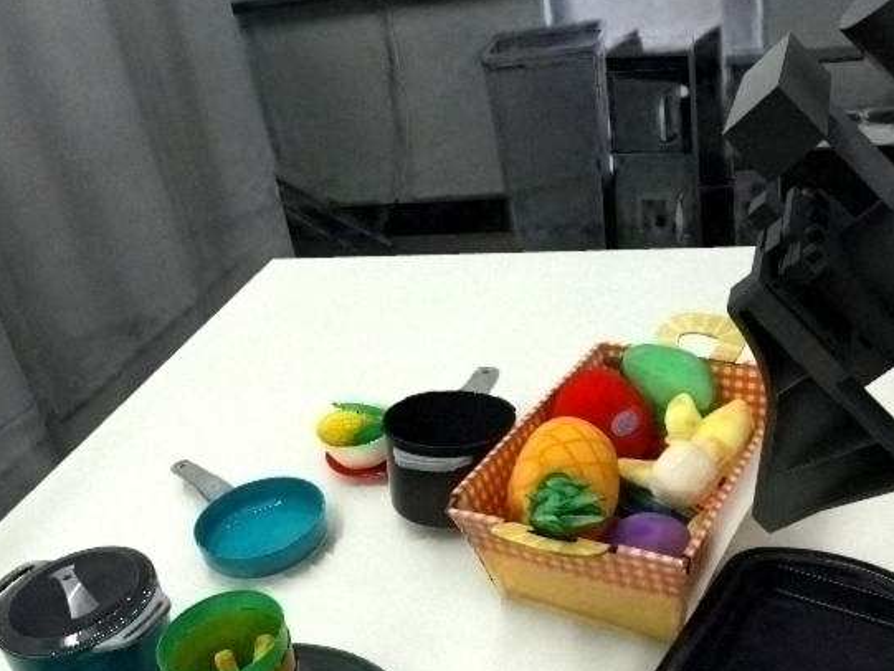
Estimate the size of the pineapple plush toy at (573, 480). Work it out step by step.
True size ≈ 7.7 cm
Endpoints: (519, 457), (617, 500)
Size in pixels = sqrt((617 - 519)^2 + (500 - 457)^2) = 107 px
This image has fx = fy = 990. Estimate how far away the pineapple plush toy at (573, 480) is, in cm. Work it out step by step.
Distance from the camera = focal length * true size / size in pixels = 990 * 7.7 / 107 = 71.2 cm
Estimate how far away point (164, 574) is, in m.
0.845
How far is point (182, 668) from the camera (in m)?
0.612
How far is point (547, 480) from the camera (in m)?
0.674
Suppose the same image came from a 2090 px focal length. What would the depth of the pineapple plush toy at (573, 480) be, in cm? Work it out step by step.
Distance from the camera = focal length * true size / size in pixels = 2090 * 7.7 / 107 = 150.4 cm
